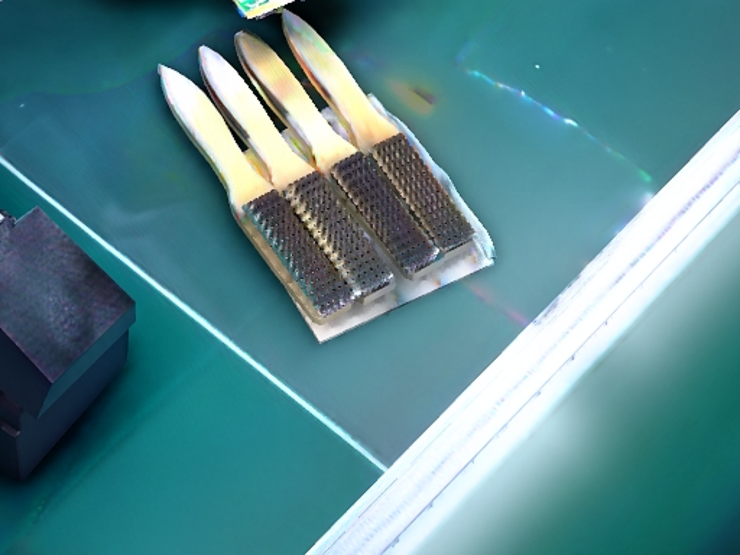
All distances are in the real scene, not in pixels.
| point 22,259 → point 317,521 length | 0.24m |
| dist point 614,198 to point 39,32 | 0.37m |
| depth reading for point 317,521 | 1.58m |
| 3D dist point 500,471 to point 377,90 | 0.27m |
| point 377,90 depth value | 1.72m |
